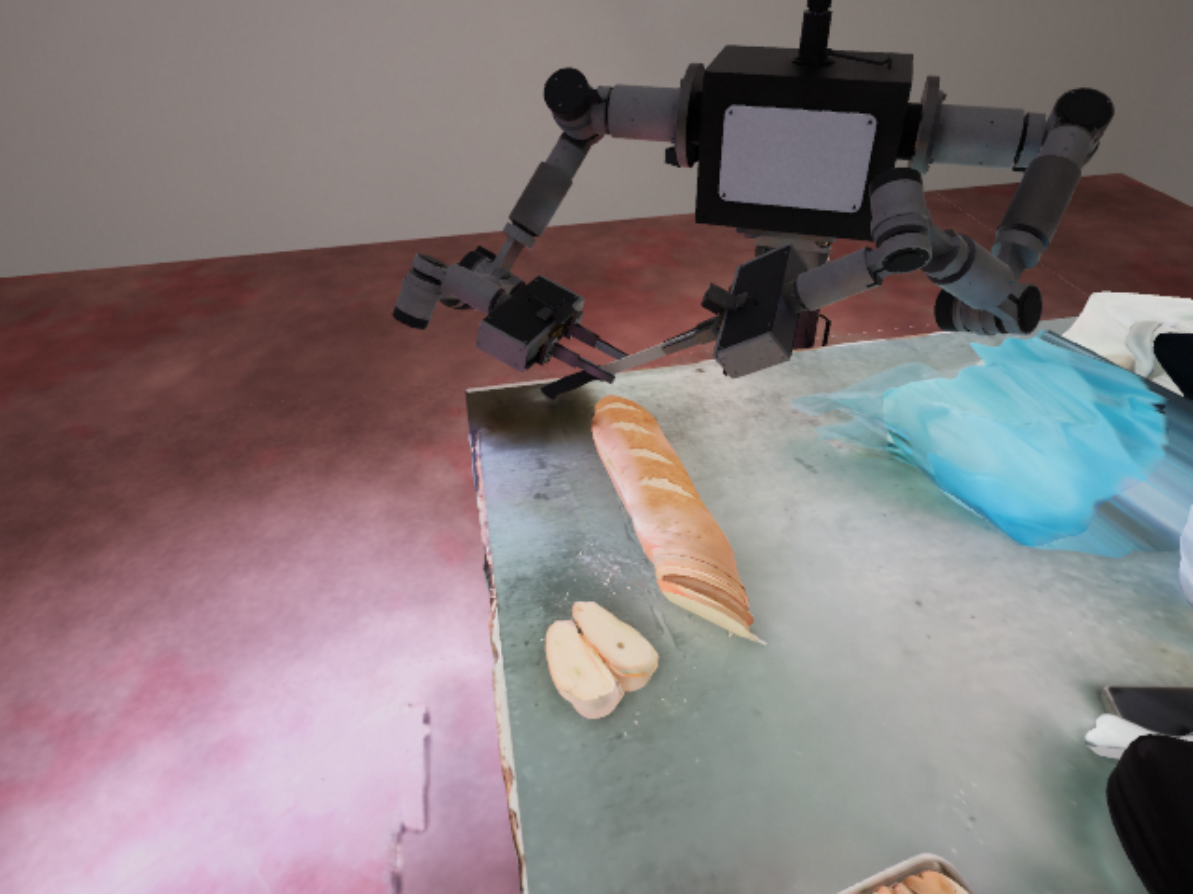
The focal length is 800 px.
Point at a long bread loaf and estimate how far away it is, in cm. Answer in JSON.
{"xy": [668, 509], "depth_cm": 110.0}
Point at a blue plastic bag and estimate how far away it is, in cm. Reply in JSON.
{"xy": [1111, 485], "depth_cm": 105.8}
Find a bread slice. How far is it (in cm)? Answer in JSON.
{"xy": [601, 632], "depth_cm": 97.5}
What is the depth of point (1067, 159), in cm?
104.0
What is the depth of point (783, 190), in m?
1.214
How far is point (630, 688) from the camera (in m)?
0.937
